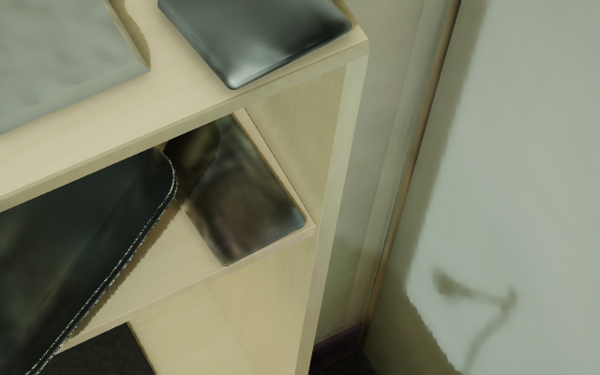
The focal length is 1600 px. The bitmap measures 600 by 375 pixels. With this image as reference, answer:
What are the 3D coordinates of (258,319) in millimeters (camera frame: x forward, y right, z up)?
(1676, -44, -138)

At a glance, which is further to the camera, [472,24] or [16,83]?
[472,24]

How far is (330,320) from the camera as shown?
250.3 cm

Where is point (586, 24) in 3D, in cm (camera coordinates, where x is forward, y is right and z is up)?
(155.9, 27.8, 15.8)

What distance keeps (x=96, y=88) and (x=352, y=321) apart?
152.6 cm

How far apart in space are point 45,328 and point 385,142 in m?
0.919

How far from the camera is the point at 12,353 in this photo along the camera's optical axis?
1.179 metres

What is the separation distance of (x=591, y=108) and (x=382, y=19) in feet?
0.901

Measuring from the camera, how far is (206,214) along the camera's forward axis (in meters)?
1.344

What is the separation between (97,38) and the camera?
1.081 m

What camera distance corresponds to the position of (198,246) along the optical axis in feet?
4.378

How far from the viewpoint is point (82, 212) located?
1218mm

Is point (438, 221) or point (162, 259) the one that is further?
point (438, 221)

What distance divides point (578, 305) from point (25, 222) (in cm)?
82.4

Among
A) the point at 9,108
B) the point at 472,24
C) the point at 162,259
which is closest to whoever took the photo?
the point at 9,108

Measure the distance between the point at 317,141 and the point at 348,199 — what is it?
34.76 inches

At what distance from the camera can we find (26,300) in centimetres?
118.5

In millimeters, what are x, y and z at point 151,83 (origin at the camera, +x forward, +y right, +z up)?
(1086, -101, 70)

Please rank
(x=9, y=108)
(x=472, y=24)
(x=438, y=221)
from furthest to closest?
1. (x=438, y=221)
2. (x=472, y=24)
3. (x=9, y=108)

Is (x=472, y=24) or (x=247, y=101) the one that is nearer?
(x=247, y=101)

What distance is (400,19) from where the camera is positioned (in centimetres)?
179.2

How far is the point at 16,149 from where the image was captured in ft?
3.458

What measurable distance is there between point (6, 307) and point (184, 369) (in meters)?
0.623
